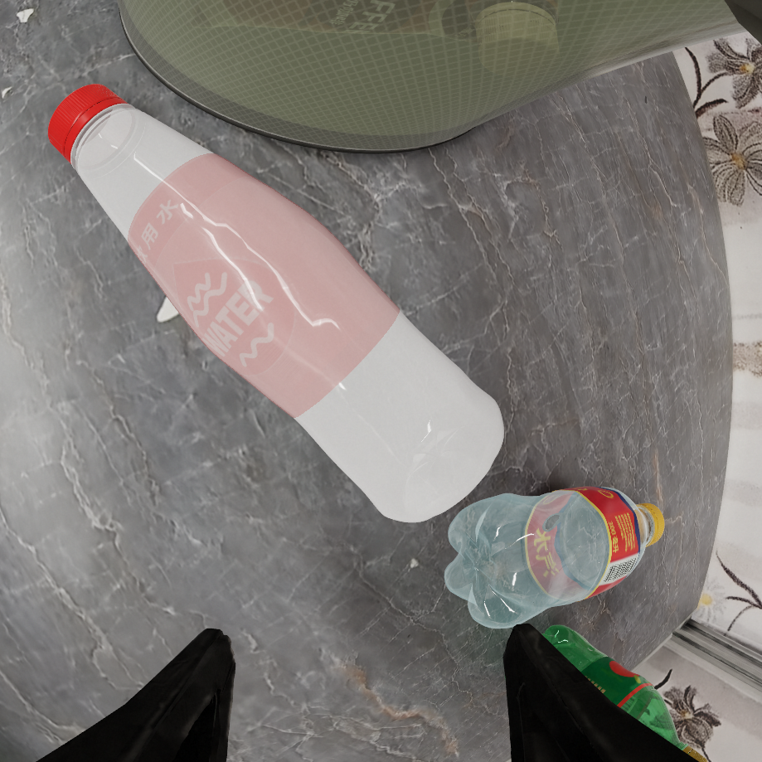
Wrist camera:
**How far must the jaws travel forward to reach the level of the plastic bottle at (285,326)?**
About 5.4 cm.

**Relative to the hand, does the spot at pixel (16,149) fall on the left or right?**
Left.

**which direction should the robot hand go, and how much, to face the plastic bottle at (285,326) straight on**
2.3 cm left; 6.5 cm up.

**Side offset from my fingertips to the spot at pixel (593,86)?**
15.9 cm right.

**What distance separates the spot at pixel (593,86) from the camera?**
About 20.1 cm.

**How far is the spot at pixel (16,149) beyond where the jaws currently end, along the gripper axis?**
About 8.6 cm.

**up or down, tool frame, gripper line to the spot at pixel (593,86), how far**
21.9 cm up.

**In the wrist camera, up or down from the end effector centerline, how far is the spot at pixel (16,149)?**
14.4 cm up.

